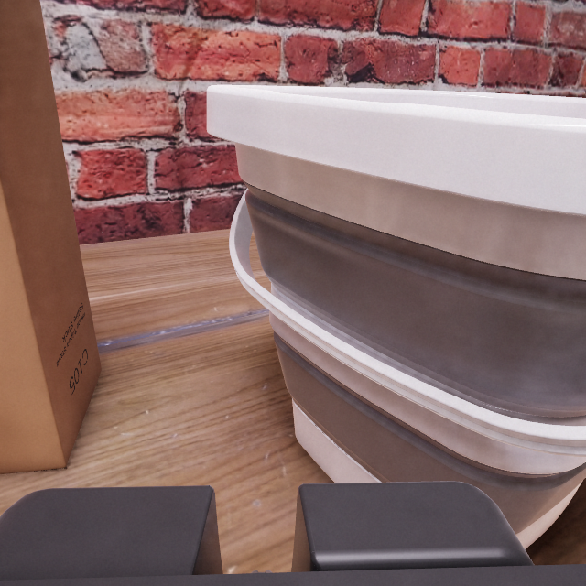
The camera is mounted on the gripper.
- point (509, 369) depth along approach from the jaw tips: 0.020m
- point (156, 427) L/R of the jaws: left
- fingertip approach distance point (156, 427): 0.159m
- point (488, 445) relative offset (hand frame): right 0.080m, up 0.023m, forward 0.031m
- sideways move to point (509, 369): right 0.077m
